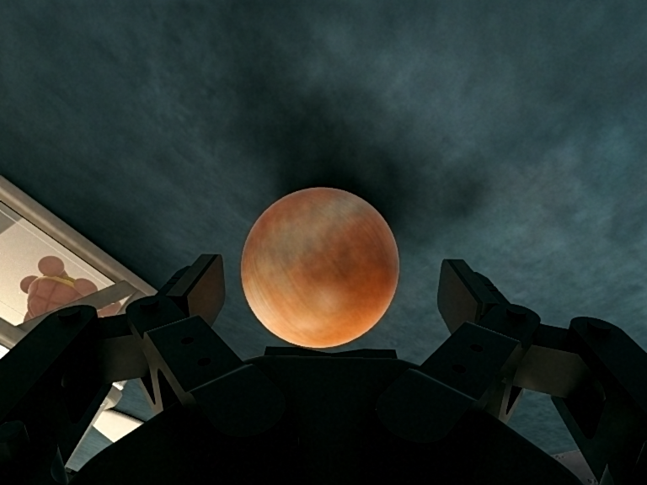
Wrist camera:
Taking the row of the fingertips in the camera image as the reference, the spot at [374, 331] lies below it.
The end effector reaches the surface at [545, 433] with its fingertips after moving 143 mm to the right, 140 mm down and 53 mm forward.
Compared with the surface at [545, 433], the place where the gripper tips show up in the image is higher.
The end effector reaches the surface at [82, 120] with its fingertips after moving 115 mm to the left, 58 mm up and 39 mm forward.
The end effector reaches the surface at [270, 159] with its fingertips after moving 27 mm to the left, 42 mm up and 23 mm forward.
